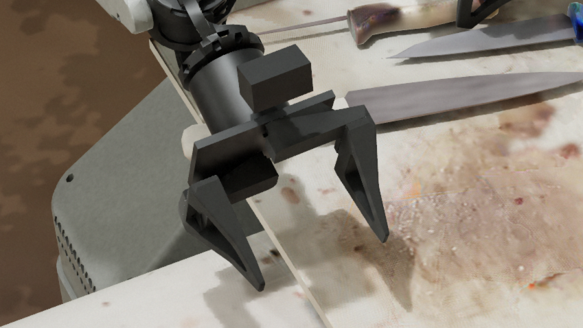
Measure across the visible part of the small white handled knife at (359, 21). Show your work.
Physical span ≈ 3.0 cm
Endpoints: (356, 6), (364, 41)
Span in pixels = √((364 - 356)² + (41 - 6)²) = 36 px
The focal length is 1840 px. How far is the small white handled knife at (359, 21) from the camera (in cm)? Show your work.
Depth = focal length × physical span / span in pixels = 1840 × 3.0 / 36 = 153.3 cm
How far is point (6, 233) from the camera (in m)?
2.539
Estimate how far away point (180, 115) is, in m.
2.068
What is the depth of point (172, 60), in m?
1.470
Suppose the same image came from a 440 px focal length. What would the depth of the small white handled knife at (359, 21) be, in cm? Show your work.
Depth = focal length × physical span / span in pixels = 440 × 3.0 / 36 = 36.7 cm
